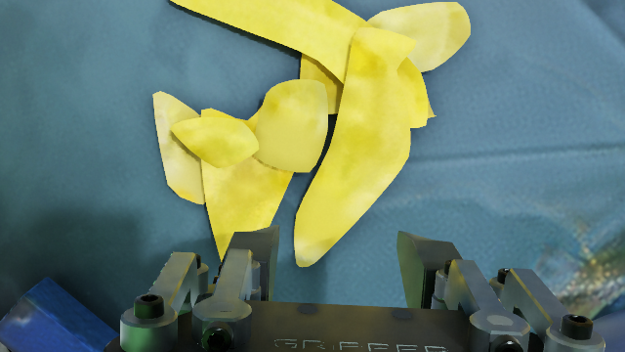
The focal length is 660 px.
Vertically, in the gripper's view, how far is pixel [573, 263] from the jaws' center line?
Target offset 3.3 cm down.
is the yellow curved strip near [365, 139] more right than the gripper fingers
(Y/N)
Y
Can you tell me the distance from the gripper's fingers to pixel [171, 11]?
About 12.7 cm straight-line.
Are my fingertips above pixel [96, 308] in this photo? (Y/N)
Y.
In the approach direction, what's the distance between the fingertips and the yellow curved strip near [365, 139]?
5.1 cm in the pointing direction.
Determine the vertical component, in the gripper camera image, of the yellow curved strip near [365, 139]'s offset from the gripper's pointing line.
The yellow curved strip near [365, 139] is 2.7 cm up.
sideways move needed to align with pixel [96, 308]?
That's 11.3 cm to the left.
